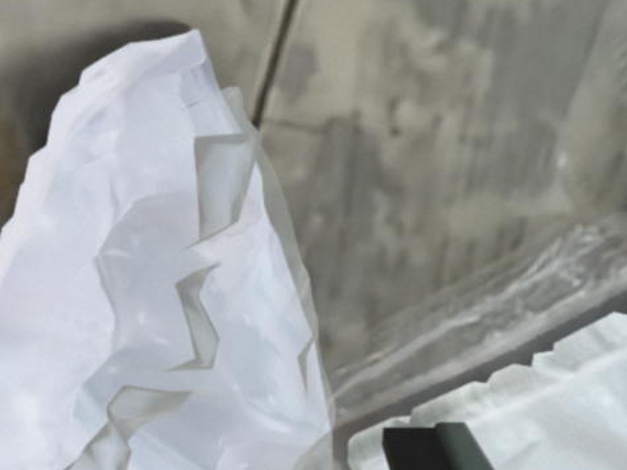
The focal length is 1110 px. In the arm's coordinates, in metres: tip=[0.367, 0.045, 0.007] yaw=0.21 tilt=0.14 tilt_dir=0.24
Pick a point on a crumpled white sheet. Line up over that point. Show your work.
Crumpled white sheet: pixel (133, 378)
Spot straight below the gripper: (80, 218)
Offset right in the picture: about 0.012 m
Offset up in the picture: about -0.041 m
Picture right, in the arm's axes = (cos(yaw), sin(yaw)) = (cos(0.21), sin(0.21)) = (0.978, 0.208)
Picture up, in the arm's axes = (-sin(yaw), cos(yaw)) = (-0.208, 0.978)
Move = offset right * picture right + offset up * picture up = 0.012 * (0.978, 0.208) + (-0.041) * (-0.208, 0.978) = (0.020, -0.038) m
Goal = tip + move = (0.367, 0.045) + (0.020, -0.038) = (0.387, 0.007) m
Distance to move = sqrt(0.020^2 + (-0.038)^2) = 0.043 m
Lined up before the move (within 0.02 m)? 0.043 >= 0.02, so no
